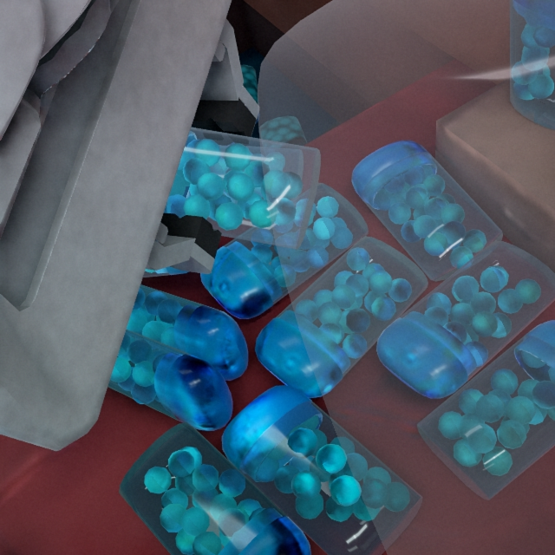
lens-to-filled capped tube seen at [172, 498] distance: 26.7 centimeters.
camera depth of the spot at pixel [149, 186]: 21.5 centimeters.
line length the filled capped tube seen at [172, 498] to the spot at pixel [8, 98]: 16.3 centimeters.
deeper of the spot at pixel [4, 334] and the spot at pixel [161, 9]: The spot at pixel [161, 9].
